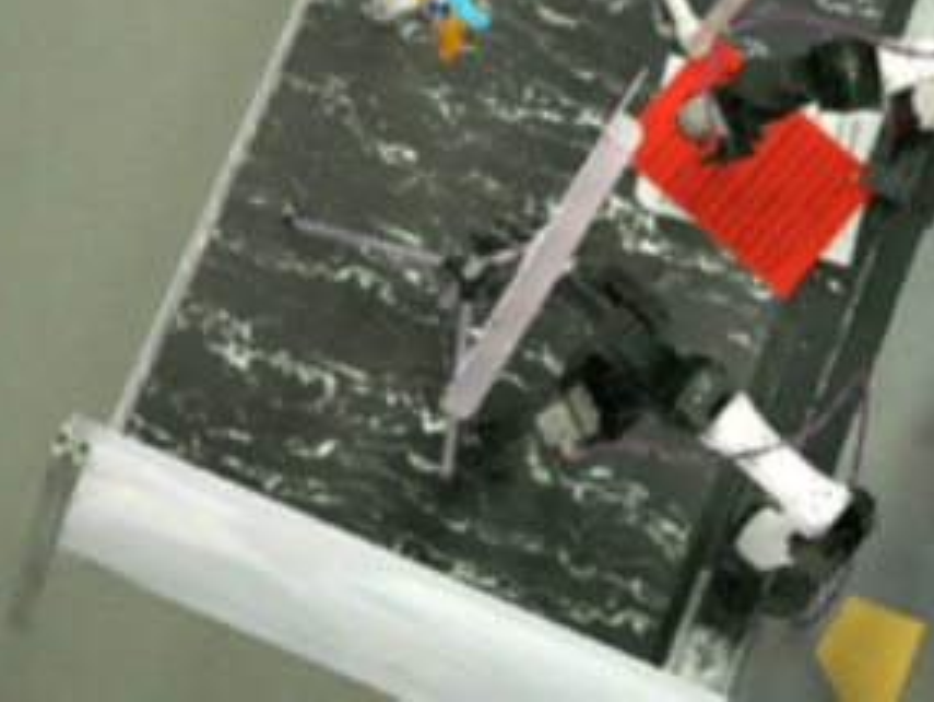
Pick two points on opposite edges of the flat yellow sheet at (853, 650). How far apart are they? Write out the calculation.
Physical size ≈ 11.6 cm
Edge pixels: (822, 639), (907, 671)
Size in the image = √((907 - 822)² + (671 - 639)²) = 91 px
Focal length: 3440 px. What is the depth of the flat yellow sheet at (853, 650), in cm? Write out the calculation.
Depth = focal length · physical size / size in the image = 3440 · 11.6 / 91 = 438.5 cm
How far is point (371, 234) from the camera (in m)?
4.37
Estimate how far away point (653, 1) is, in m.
4.53
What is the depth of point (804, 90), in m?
4.10
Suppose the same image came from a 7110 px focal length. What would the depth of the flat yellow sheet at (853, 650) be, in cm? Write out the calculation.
Depth = focal length · physical size / size in the image = 7110 · 11.6 / 91 = 906.3 cm
